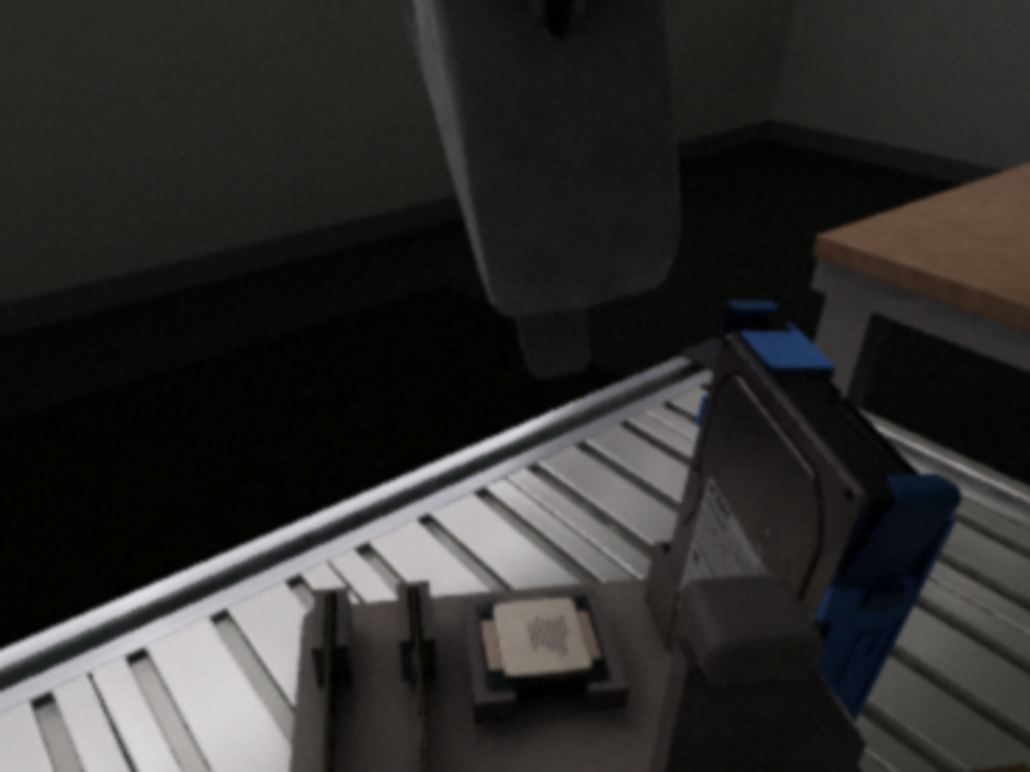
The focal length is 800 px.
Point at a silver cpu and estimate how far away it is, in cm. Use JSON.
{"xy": [537, 647], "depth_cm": 34.2}
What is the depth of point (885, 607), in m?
0.233
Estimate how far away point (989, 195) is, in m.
1.058
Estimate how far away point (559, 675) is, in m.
0.332
